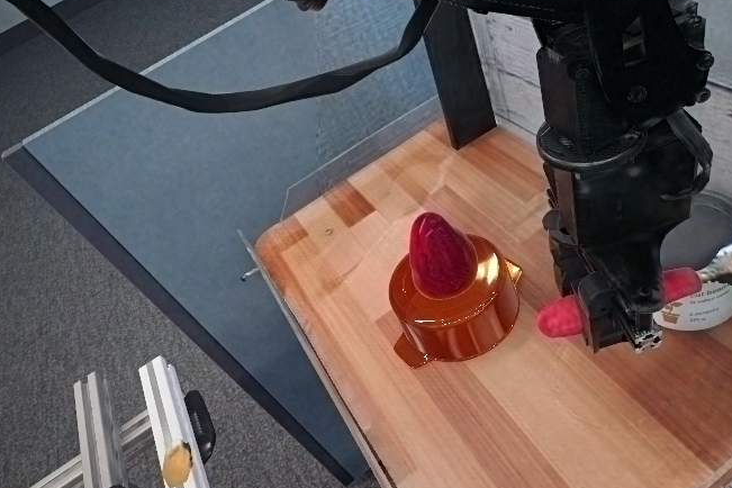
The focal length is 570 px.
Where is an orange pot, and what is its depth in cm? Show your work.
Pixel: (491, 317)
Edges: (392, 308), (517, 289)
Size in pixels = √((517 - 392)² + (308 - 289)²) = 126 px
Physical size ≈ 8.1 cm
Distance from the camera = focal length × physical size / size in pixels = 570 × 8.1 / 126 = 36.6 cm
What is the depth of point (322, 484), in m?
0.923
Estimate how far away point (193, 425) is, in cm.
42.1
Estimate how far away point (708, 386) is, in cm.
30.4
